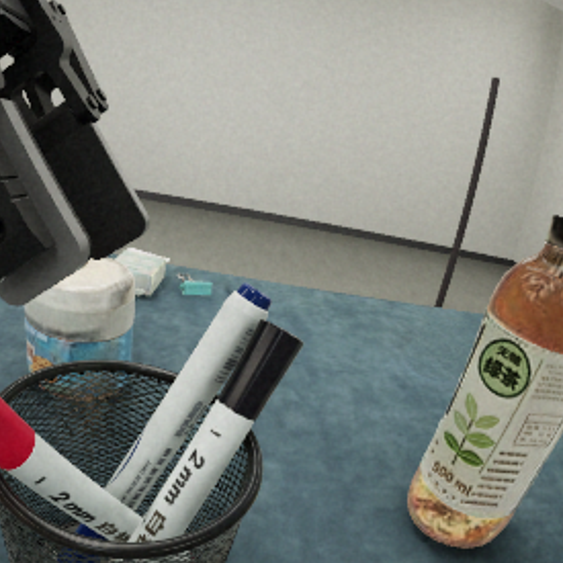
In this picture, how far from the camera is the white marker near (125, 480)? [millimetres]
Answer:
155 mm.
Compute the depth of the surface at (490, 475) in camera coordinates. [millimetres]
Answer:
206 mm.
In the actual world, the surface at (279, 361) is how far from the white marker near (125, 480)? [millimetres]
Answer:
74 mm.
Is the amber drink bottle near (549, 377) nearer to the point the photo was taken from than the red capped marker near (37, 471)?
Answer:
No.
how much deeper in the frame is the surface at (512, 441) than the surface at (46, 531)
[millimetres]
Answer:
106 mm.
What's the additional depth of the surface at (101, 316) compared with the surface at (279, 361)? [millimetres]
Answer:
122 mm.
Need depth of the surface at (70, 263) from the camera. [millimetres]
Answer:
83 mm.
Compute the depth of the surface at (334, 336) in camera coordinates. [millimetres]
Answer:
477 mm.
